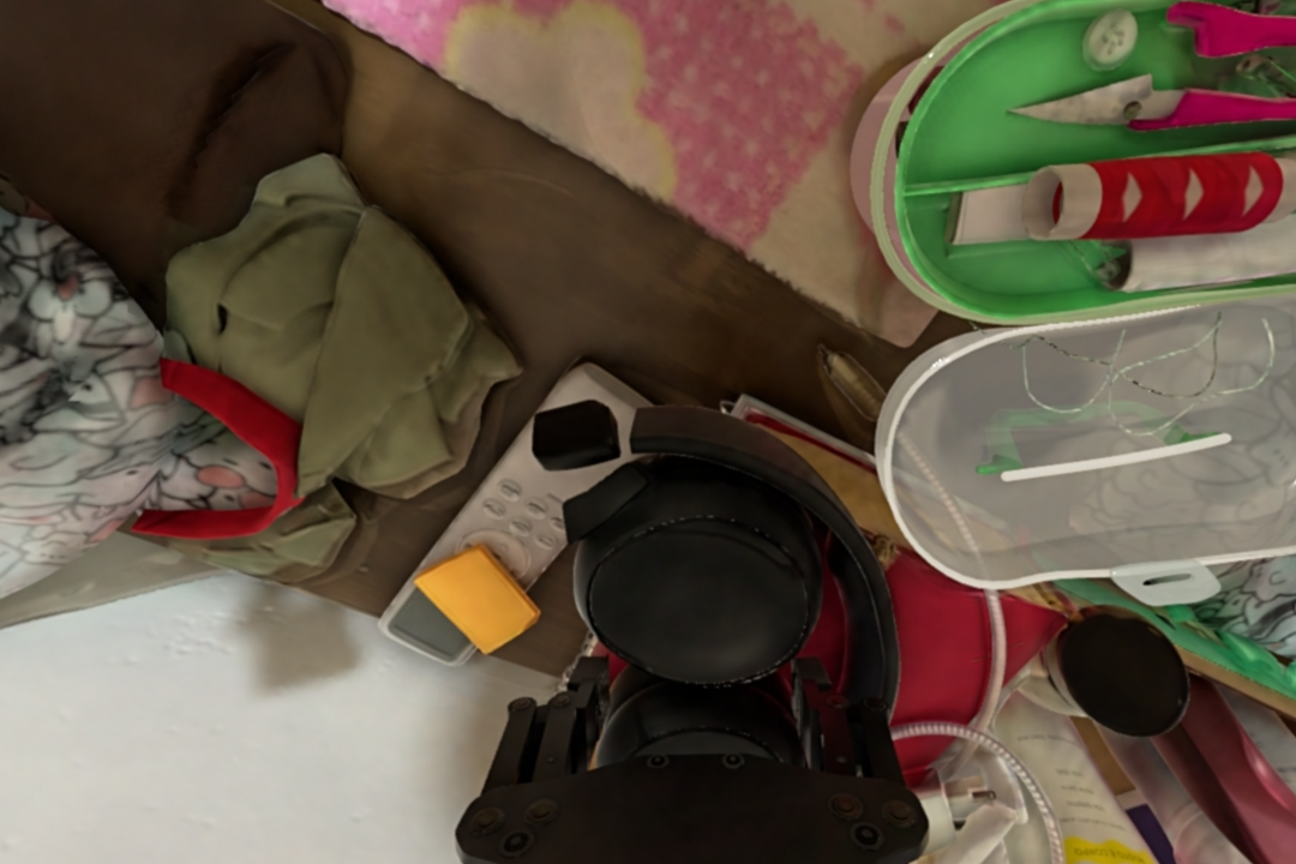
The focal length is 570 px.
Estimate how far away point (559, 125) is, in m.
0.193
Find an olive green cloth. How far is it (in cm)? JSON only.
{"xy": [382, 379], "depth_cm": 19.8}
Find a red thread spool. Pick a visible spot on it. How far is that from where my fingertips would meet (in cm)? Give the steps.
Where the fingertips would meet: at (700, 678), depth ≈ 18.2 cm
Red thread spool: at (1205, 183), depth ≈ 12.5 cm
Ahead = object depth - fingertip depth = 12.5 - 18.2 = -5.7 cm
Right of the fingertips ≈ 11.1 cm
Down from the fingertips ≈ -13.7 cm
Straight-line distance = √(ahead² + right² + down²) = √((-5.7)² + 11.1² + (-13.7)²) = 18.5 cm
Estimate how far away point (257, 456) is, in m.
0.223
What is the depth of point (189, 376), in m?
0.204
